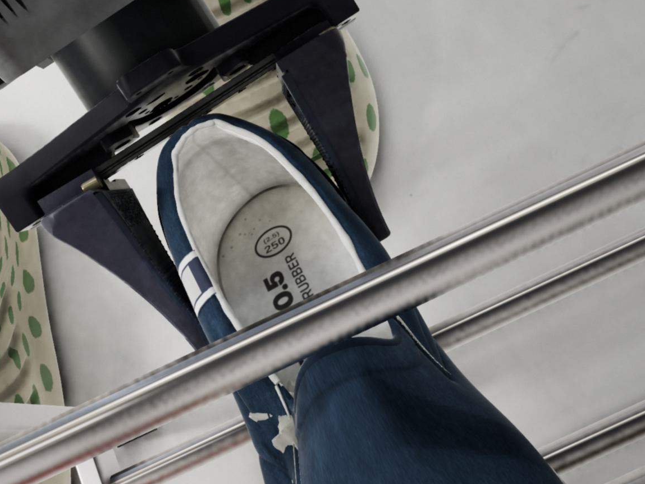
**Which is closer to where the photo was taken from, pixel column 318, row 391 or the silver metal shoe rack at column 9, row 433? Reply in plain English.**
Out of pixel column 318, row 391 and the silver metal shoe rack at column 9, row 433, closest to the camera is pixel column 318, row 391.

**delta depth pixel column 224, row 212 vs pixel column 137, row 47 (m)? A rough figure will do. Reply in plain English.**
Pixel column 224, row 212 sits deeper in the scene than pixel column 137, row 47, by 0.07 m.

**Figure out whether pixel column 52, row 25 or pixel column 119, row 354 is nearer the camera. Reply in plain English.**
In the comparison between pixel column 119, row 354 and pixel column 52, row 25, the closer to the camera is pixel column 52, row 25.

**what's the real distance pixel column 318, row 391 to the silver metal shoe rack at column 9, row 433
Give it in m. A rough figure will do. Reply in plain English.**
Between pixel column 318, row 391 and the silver metal shoe rack at column 9, row 433, the distance is 0.12 m.

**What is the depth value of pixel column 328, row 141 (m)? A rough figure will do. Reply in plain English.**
In camera coordinates, pixel column 328, row 141 has a depth of 0.25 m.

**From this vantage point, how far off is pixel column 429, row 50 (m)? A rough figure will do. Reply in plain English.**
Along the camera's viewing axis, pixel column 429, row 50 is 0.41 m out.

